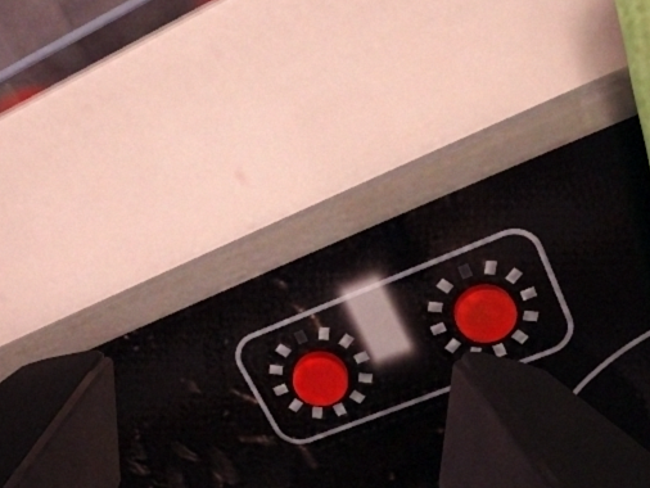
1. what is distance of point [332, 364] to the camera
[millimeters] Number only.
125
2. what is distance of point [326, 442] to the camera
[millimeters] Number only.
135
3. what is distance of point [112, 114] to the camera
[millimeters] Number only.
115
4. what is distance of point [213, 118] to the camera
[millimeters] Number only.
115
5. what is distance of point [294, 7] to the camera
[millimeters] Number only.
108
